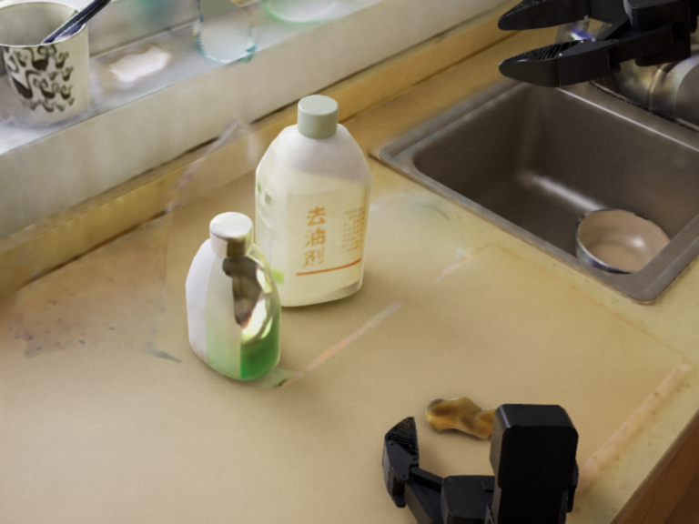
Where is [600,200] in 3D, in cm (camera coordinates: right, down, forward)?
(38.0, -9.3, 130.6)

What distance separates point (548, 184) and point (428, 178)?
0.373 metres

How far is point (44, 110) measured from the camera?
2.674 feet

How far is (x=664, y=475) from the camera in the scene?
110.6 cm

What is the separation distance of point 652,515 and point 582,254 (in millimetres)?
406

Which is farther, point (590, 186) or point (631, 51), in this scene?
point (590, 186)

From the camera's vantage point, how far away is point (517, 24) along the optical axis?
80.9 cm

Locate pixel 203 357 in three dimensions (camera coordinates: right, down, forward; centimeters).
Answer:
(-13.4, 8.7, 78.8)

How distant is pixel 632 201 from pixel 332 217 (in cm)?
64.3

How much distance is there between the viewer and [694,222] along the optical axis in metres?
1.036

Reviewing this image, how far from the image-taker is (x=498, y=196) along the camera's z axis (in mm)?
1330

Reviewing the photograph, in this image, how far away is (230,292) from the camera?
0.722m

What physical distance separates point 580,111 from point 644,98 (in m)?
0.099

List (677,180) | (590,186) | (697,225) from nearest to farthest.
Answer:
(697,225) < (677,180) < (590,186)

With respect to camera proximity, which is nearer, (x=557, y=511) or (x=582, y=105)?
(x=557, y=511)

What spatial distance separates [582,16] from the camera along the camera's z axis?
80.1cm

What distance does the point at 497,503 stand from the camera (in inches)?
21.26
